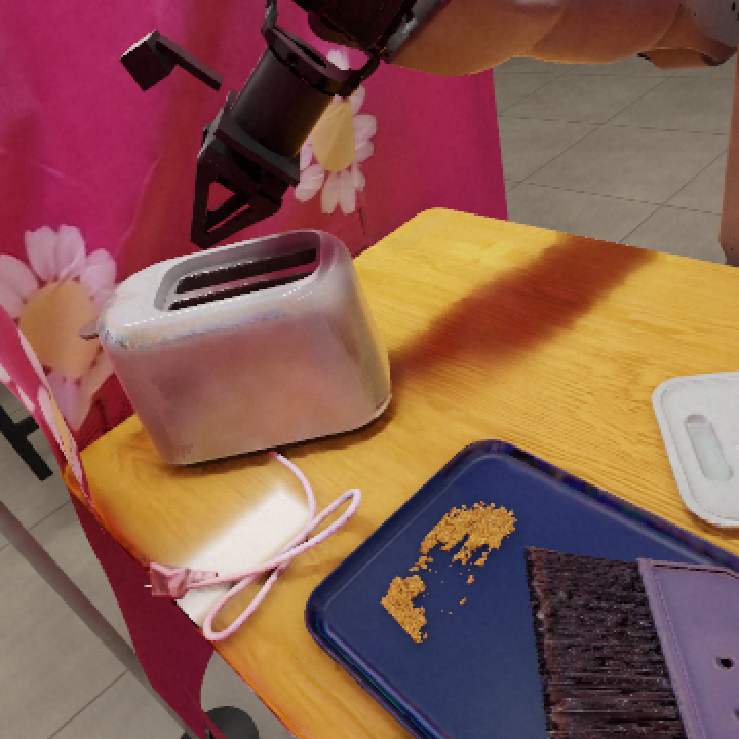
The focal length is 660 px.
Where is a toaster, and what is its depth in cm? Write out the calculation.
Pixel: (267, 343)
Edge pixels: (119, 381), (375, 319)
Apparent size = √((375 - 119)² + (381 - 319)²) = 263 px
Actual size ≈ 22.6 cm
Depth = focal length · actual size / apparent size = 660 · 22.6 / 263 = 56.7 cm
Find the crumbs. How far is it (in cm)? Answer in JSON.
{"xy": [462, 522], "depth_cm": 50.0}
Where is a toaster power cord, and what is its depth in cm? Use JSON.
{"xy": [284, 559], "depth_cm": 49.3}
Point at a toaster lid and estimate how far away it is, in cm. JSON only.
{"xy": [735, 454], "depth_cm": 48.6}
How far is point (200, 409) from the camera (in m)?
0.569
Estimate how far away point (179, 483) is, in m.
0.616
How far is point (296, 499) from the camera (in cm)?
56.5
